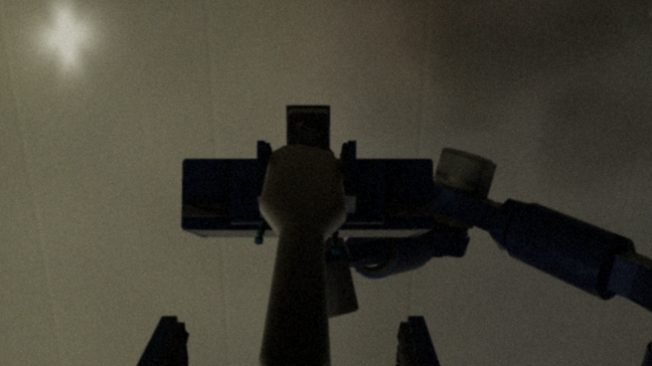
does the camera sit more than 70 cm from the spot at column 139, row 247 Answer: yes
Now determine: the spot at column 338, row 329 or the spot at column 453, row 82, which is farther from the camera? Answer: spot at column 338, row 329
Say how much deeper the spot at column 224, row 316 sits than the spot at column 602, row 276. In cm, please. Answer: 49.0
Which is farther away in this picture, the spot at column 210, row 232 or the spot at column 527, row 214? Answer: spot at column 527, row 214
